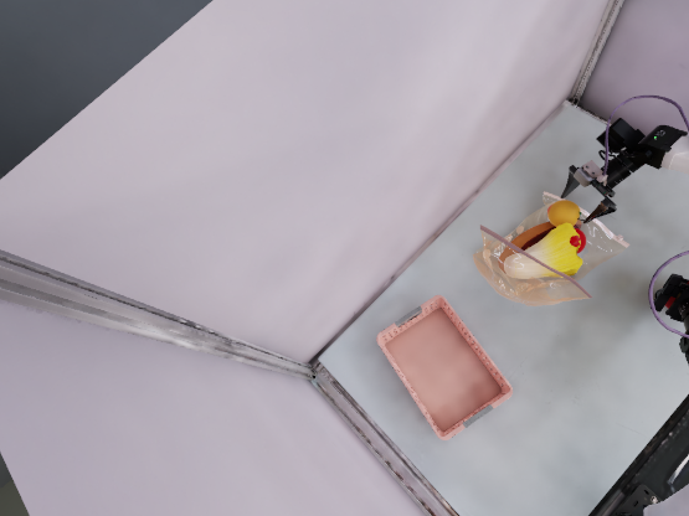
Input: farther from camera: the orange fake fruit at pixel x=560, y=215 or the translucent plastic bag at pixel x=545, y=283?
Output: the orange fake fruit
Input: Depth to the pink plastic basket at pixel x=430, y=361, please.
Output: approx. 110.2 centimeters
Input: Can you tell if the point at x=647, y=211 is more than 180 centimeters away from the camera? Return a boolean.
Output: false
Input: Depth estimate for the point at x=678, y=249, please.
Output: approx. 106.8 centimeters
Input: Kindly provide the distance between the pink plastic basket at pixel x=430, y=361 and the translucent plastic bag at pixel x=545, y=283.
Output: approx. 39.8 centimeters
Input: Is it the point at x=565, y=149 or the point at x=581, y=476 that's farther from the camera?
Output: the point at x=565, y=149
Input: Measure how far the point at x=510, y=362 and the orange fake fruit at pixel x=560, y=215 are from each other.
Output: approx. 40.7 centimeters
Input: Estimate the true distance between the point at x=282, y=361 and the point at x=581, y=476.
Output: approx. 74.3 centimeters
